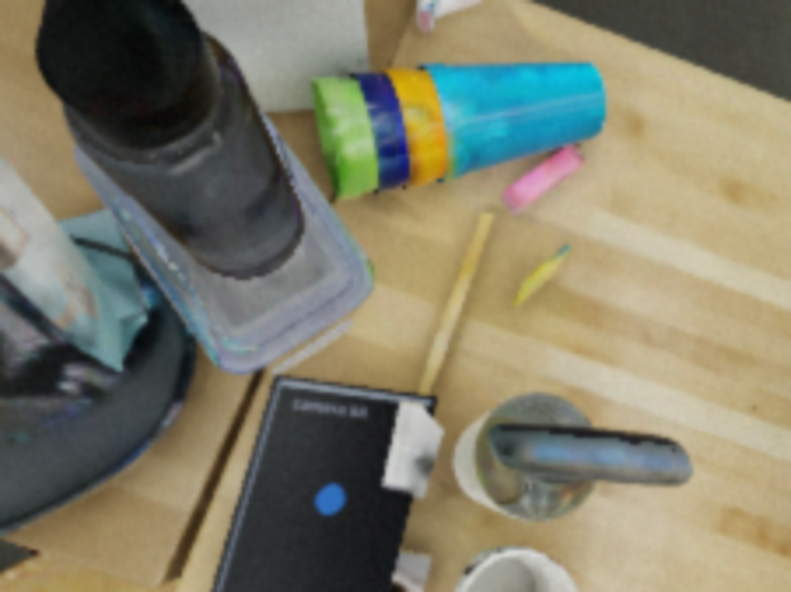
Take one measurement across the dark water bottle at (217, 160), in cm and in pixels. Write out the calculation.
Actual size ≈ 7.6 cm
Edges: (140, 205), (268, 132)
Size in the image = √((268 - 140)² + (205 - 132)²) = 147 px
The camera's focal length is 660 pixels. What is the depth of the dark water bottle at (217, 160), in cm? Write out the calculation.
Depth = focal length × actual size / size in the image = 660 × 7.6 / 147 = 34.1 cm
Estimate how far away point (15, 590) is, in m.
0.638
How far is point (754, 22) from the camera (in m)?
1.816
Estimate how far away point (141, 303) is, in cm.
51.2
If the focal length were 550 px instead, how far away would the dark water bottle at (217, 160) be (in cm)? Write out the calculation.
Depth = focal length × actual size / size in the image = 550 × 7.6 / 147 = 28.4 cm
